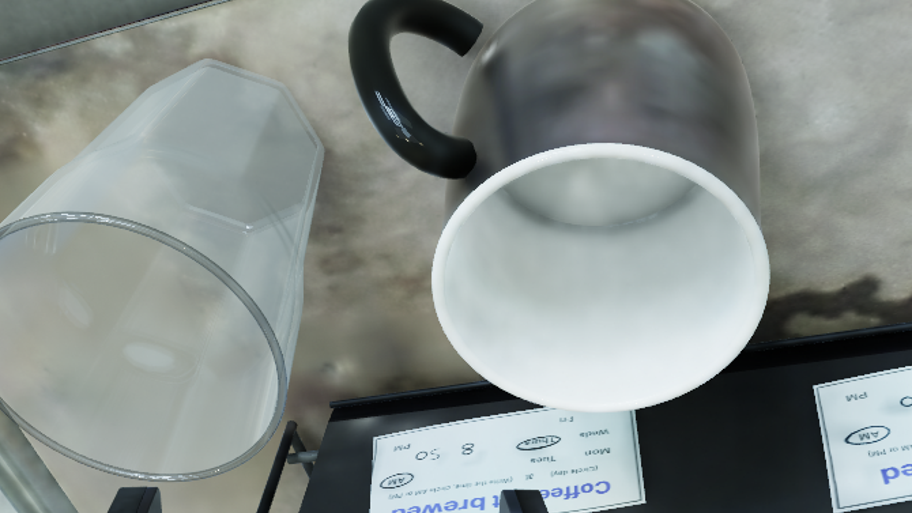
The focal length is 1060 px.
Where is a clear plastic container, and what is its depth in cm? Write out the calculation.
Location: (159, 359)
Edges: (28, 433), (324, 151)
Size in pixels = √((324 - 28)² + (433 - 151)²) = 409 px
True size ≈ 13.0 cm
Distance from the camera = focal length × true size / size in pixels = 1060 × 13.0 / 409 = 33.7 cm
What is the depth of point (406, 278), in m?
0.393
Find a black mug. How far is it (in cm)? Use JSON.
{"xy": [603, 150], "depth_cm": 23.8}
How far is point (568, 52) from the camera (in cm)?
27.3
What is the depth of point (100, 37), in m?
0.352
